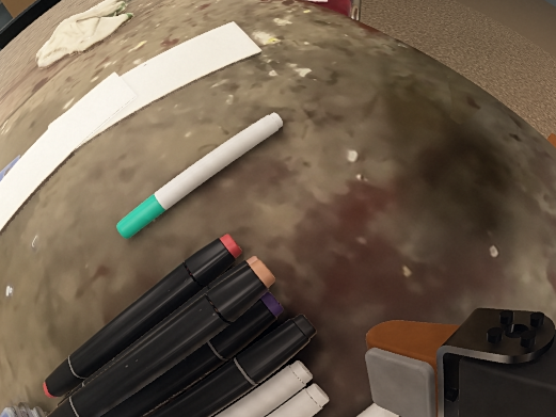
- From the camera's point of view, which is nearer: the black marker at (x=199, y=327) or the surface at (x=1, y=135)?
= black marker at (x=199, y=327)
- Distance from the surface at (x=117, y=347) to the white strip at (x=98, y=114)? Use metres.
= 0.223
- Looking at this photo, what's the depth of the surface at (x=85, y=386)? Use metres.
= 0.102
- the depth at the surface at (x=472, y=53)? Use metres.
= 1.227
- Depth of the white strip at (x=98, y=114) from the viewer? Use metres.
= 0.245
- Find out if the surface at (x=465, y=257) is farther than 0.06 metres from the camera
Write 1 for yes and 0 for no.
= 1
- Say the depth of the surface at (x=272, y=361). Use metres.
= 0.113
